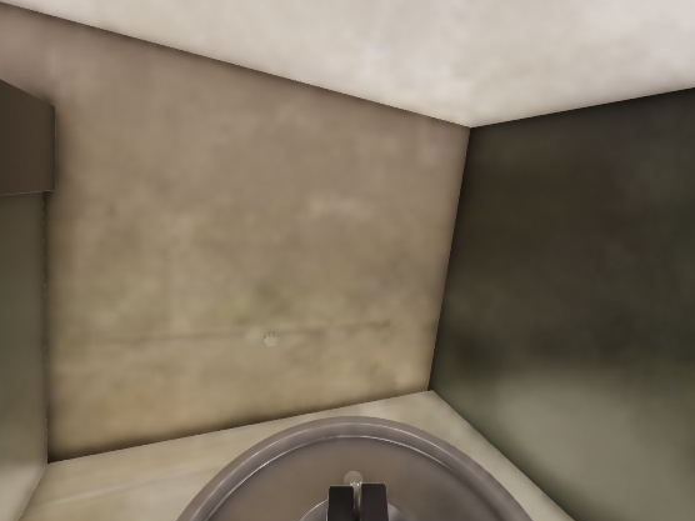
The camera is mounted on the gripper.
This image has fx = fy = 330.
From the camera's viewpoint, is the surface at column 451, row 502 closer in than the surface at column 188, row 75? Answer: yes
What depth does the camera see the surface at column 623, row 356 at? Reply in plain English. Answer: The surface at column 623, row 356 lies at roughly 18.5 centimeters from the camera.
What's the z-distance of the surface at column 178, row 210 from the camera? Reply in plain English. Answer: The surface at column 178, row 210 lies at roughly 20.8 centimeters from the camera.
